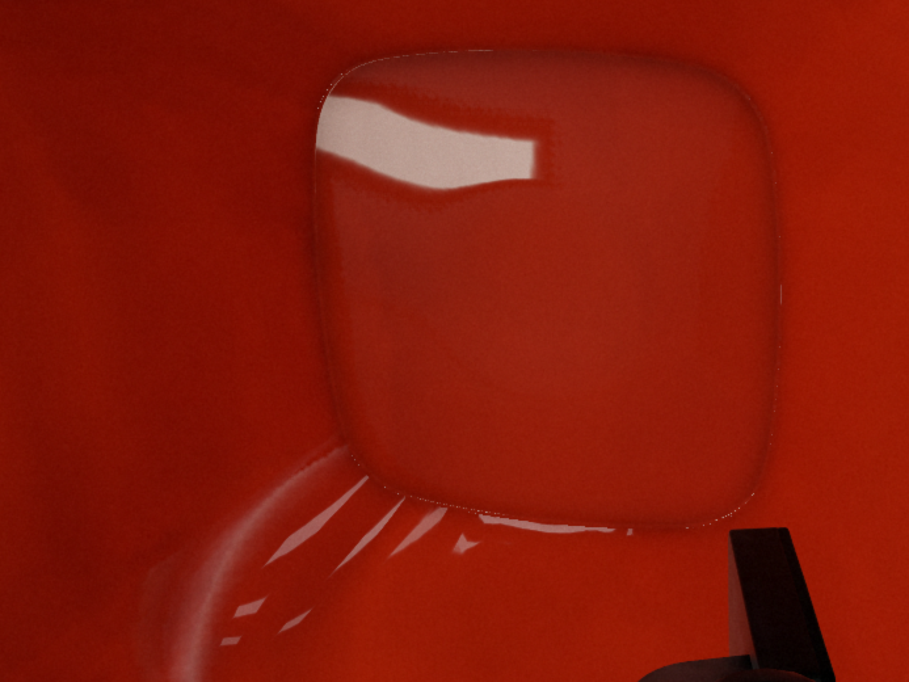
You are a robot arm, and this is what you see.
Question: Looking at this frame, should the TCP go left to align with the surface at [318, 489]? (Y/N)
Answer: Y

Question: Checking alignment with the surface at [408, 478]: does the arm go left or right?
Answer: left

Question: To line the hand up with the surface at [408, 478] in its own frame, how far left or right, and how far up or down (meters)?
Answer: 0.079m left; 0.048m down

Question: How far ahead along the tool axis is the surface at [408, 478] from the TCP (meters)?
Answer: 0.166m

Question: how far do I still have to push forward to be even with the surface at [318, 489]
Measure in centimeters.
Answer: 16.4cm

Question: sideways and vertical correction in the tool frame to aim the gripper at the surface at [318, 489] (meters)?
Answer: 0.100m left; 0.050m down

